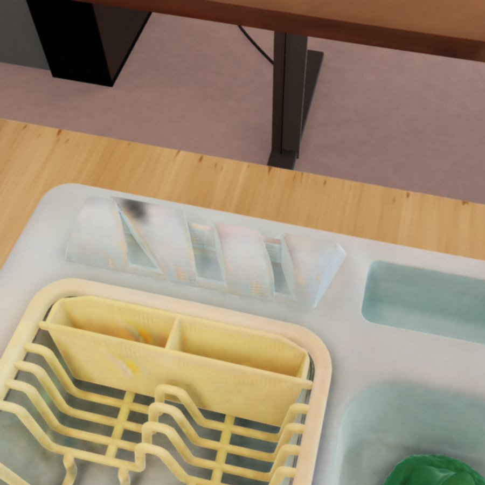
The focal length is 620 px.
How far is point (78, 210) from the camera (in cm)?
30.0
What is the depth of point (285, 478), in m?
0.26
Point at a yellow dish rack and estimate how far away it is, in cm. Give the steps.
Pixel: (84, 332)
Opposite edges: (16, 414), (324, 414)
Size in pixels = 324 - 16 = 308 px
Physical size ≈ 12.1 cm
Depth = focal length * physical size / size in pixels = 620 * 12.1 / 308 = 24.4 cm
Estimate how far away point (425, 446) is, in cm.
29.6
